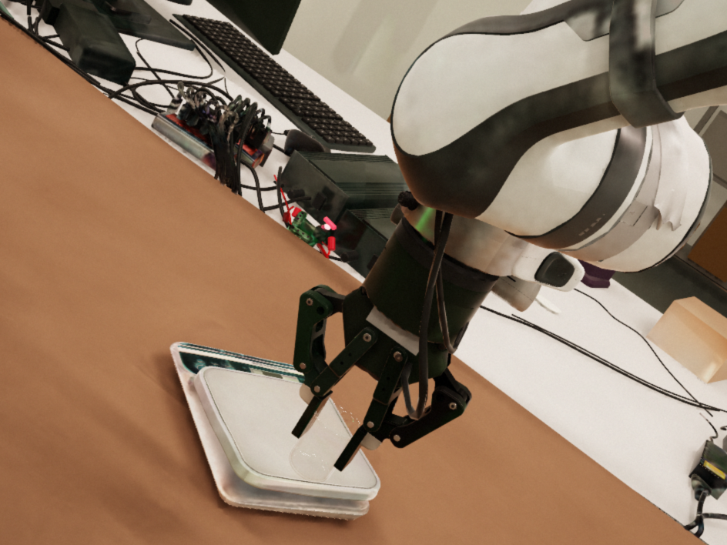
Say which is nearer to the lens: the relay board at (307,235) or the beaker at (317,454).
beaker

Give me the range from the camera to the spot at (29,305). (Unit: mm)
927

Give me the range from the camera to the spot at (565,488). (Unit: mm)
1156

